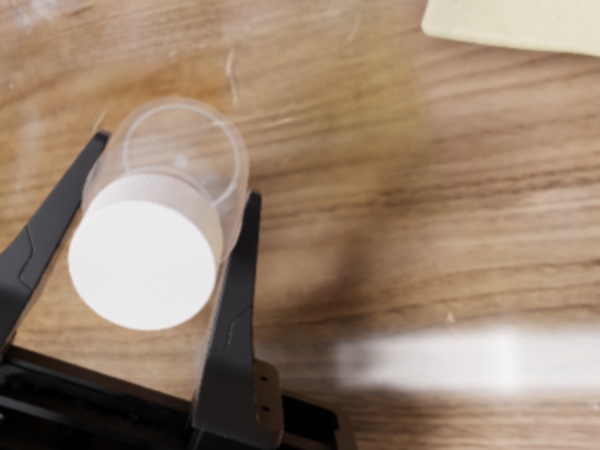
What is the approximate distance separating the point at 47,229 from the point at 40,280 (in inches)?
0.63

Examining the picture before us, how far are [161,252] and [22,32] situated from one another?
247mm

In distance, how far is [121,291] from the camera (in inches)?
8.65

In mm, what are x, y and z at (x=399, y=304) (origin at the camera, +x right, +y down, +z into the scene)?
(40, 32, 331)

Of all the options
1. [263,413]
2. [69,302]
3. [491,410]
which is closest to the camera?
[263,413]

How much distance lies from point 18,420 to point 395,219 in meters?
0.15

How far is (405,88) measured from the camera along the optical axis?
1.081 ft

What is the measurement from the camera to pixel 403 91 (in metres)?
0.33

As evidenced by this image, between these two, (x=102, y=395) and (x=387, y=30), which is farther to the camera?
(x=387, y=30)

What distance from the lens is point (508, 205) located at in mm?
311

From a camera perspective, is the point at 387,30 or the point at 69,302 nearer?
the point at 387,30

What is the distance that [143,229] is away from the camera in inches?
8.37

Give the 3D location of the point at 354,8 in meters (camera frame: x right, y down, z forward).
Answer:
(0.022, -0.085, 0.339)

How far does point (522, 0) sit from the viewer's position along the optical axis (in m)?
0.30

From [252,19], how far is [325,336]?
135mm

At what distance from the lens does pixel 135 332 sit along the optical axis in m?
0.39

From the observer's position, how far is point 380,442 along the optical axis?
0.34 m
